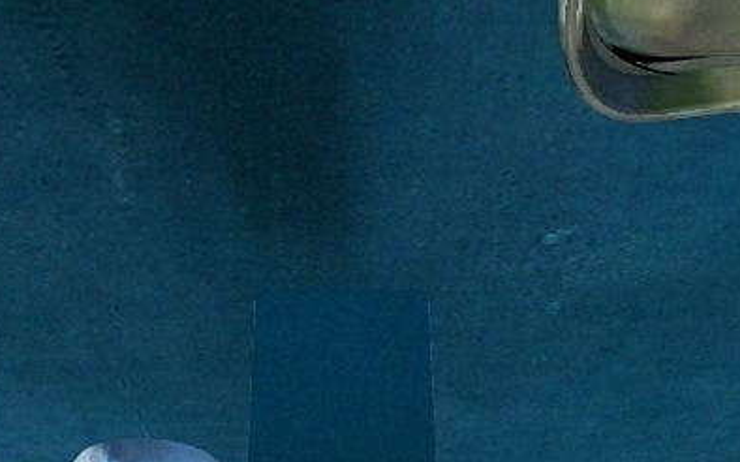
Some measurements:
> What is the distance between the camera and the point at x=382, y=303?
About 18.1cm
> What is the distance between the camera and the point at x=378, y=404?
About 17.0cm
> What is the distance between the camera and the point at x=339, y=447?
About 16.6cm
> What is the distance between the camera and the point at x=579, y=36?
About 10.9cm
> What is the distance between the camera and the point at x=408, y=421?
About 16.9cm
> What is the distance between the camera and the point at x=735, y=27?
About 11.3cm
